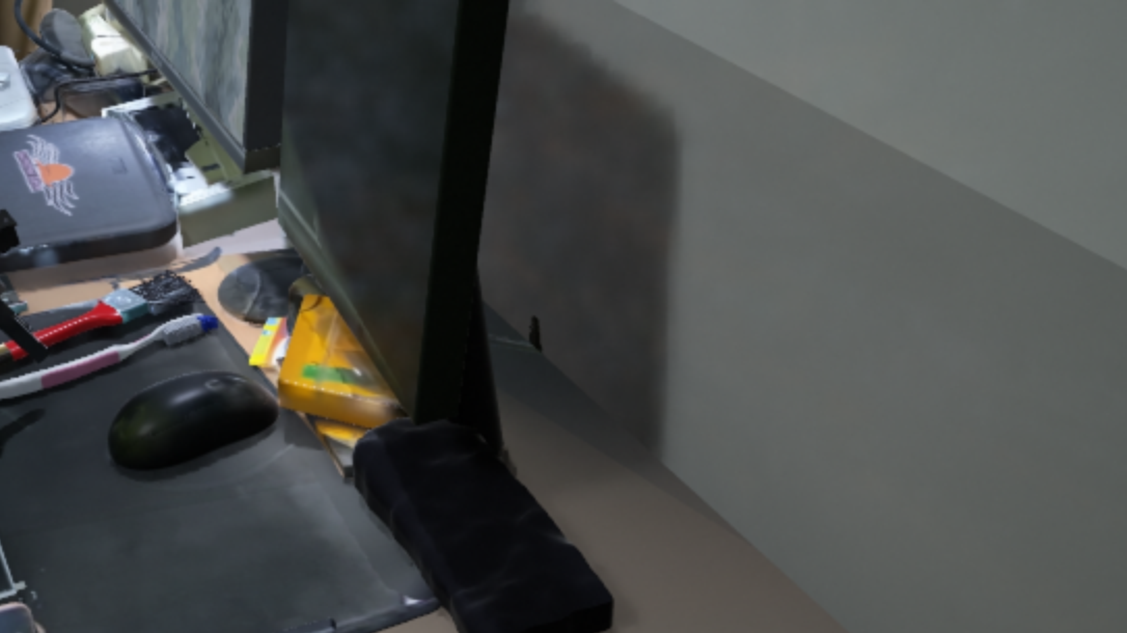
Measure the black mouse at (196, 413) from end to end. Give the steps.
Real size: about 11.9 cm
Edge pixels: (108, 443), (269, 390)
Apparent size = sqrt((269 - 108)^2 + (443 - 390)^2) = 169 px
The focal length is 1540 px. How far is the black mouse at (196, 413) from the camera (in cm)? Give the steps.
Distance from the camera = focal length * real size / apparent size = 1540 * 11.9 / 169 = 108.4 cm
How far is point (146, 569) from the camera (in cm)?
96.5
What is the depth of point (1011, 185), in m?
0.690
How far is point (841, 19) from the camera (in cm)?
76.3
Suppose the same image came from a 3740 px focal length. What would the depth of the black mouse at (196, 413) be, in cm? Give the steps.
Distance from the camera = focal length * real size / apparent size = 3740 * 11.9 / 169 = 263.3 cm
